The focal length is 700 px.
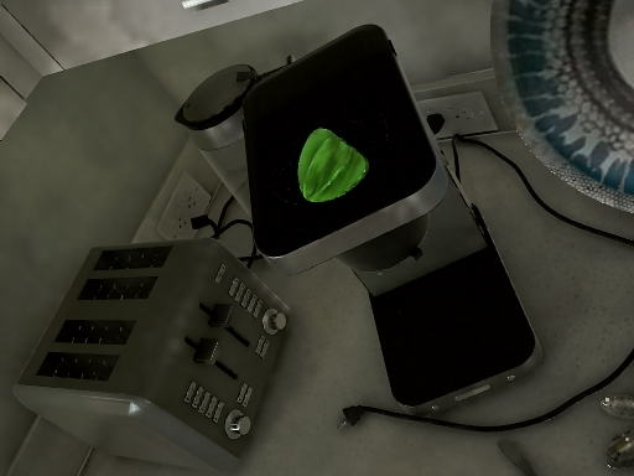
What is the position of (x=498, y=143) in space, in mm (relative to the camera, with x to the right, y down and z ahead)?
(266, -139, 1022)

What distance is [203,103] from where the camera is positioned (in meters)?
0.987

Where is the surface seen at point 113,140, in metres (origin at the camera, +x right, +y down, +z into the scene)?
(-0.328, -0.157, 1.122)

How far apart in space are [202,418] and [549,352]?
1.354ft

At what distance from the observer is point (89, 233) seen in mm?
1077

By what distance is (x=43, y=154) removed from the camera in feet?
3.336

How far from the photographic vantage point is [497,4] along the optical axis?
0.794 m

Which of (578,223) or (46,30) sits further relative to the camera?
(578,223)

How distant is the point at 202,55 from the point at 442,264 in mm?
529

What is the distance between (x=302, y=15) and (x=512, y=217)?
1.331ft

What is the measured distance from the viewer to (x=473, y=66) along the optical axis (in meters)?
0.970

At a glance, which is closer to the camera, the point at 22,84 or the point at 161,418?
the point at 22,84

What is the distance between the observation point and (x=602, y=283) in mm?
804

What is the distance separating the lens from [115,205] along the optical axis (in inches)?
44.13

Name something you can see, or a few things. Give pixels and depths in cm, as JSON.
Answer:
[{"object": "steel toaster", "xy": [124, 368], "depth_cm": 81.4}, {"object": "coffee machine", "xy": [456, 286], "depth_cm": 85.4}]

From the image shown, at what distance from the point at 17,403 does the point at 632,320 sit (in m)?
0.799

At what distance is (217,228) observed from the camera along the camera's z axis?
1185 millimetres
